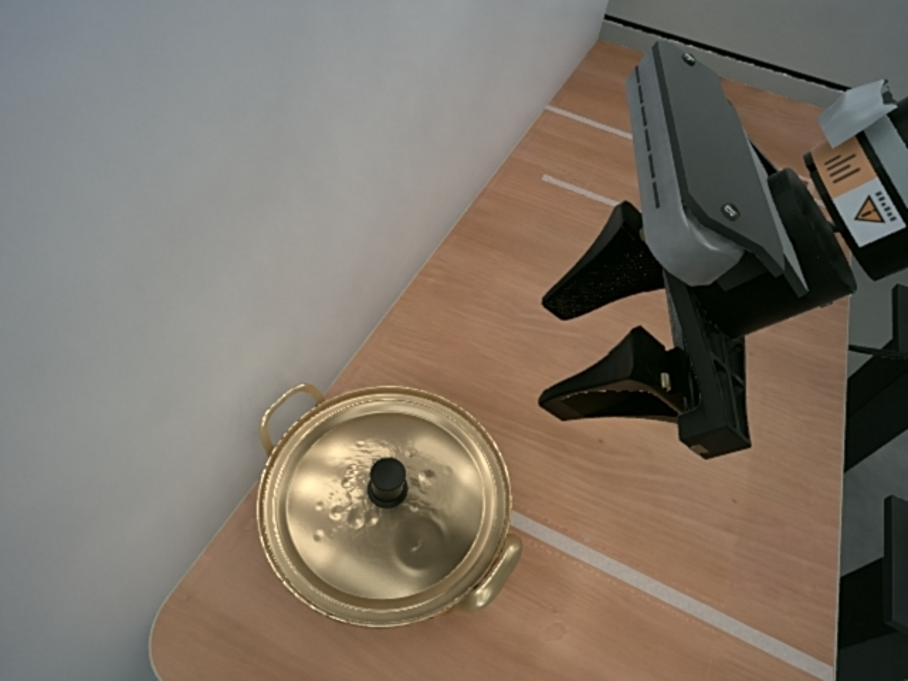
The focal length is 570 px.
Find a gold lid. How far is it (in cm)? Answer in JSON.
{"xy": [349, 524], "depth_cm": 37.0}
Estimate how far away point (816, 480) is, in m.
0.508
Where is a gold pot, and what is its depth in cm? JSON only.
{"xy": [477, 603], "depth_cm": 34.3}
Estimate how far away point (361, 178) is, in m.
0.414
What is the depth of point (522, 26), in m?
0.612
